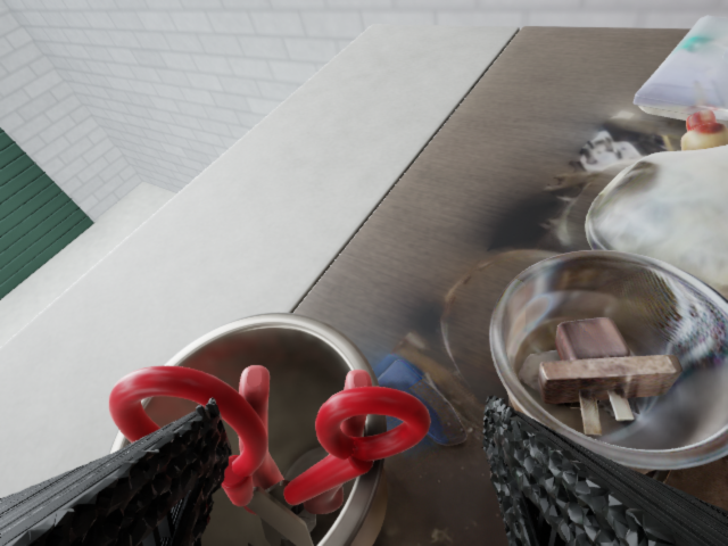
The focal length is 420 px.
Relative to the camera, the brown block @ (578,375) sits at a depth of 24.1cm.
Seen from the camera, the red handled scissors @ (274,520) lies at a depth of 22.2cm.
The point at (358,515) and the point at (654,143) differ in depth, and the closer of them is the point at (358,515).
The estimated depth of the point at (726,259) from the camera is 28.8cm.
